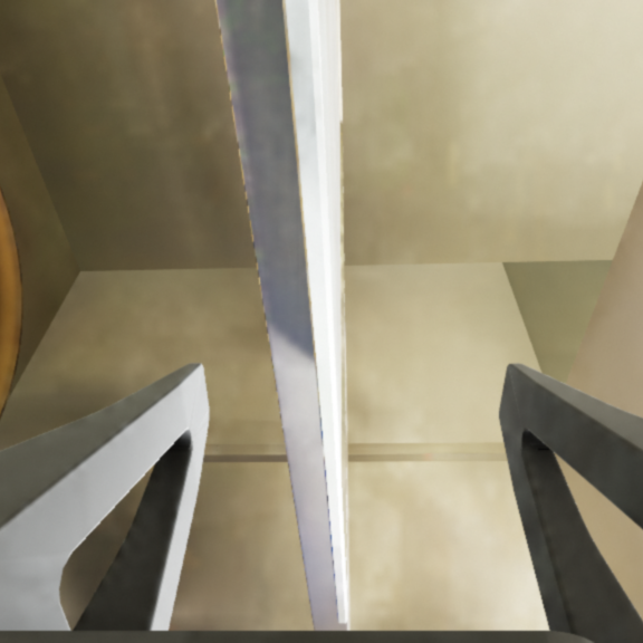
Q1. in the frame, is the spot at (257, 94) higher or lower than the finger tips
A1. higher

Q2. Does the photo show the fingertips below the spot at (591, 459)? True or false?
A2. false

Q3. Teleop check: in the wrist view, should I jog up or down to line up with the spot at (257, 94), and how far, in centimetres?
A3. up: 3.6 cm

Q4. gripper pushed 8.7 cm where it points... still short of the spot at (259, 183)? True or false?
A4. true

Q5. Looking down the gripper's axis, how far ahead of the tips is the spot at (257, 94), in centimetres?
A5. about 15.6 cm

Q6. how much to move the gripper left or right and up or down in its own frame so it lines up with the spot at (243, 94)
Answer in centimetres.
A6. left: 4.2 cm and up: 3.6 cm

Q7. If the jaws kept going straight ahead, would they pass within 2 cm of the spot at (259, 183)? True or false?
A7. false

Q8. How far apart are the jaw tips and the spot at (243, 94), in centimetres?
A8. about 16.5 cm

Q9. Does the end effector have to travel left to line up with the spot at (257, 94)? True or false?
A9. true

